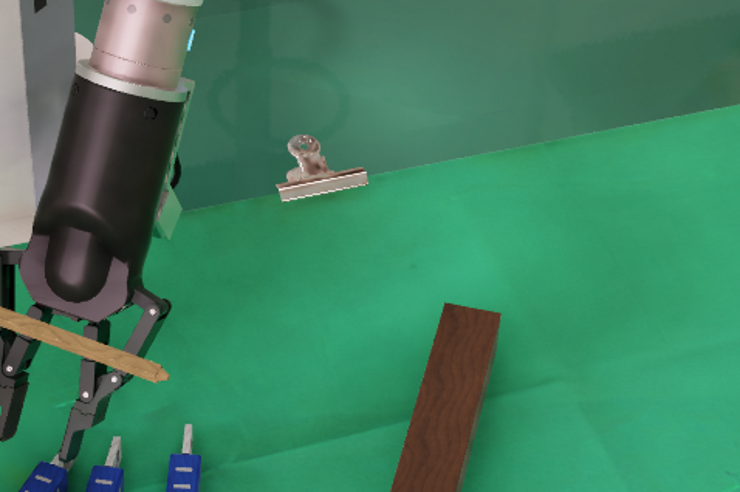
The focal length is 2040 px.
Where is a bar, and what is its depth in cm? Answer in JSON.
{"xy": [75, 344], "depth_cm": 116.4}
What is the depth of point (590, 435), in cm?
145.2
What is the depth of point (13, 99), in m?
2.017
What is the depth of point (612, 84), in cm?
289.7
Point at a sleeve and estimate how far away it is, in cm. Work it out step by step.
Pixel: (426, 486)
Edge pixels: (402, 446), (467, 462)
Size in pixels = sqrt((467 - 402)^2 + (462 - 446)^2) = 67 px
Real size: about 4.8 cm
Depth = focal length * real size / size in pixels = 2040 * 4.8 / 67 = 146.1 cm
